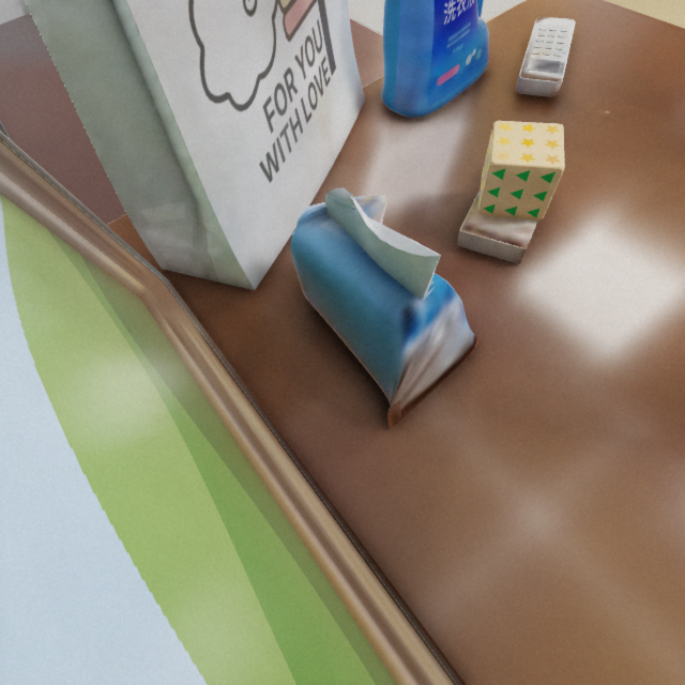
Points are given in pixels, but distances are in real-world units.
The spot at x=597, y=448 and the spot at x=450, y=544: distance? Answer: 124 mm
The tissue pack near x=381, y=339 and the flat box near x=513, y=247: distance? Answer: 169 mm
The cream patterned cube near x=521, y=153 and the blue detergent jug near x=415, y=51: distance? Answer: 190 mm
The spot at x=137, y=34 and the white remote control near x=553, y=52: distance? Answer: 494 mm
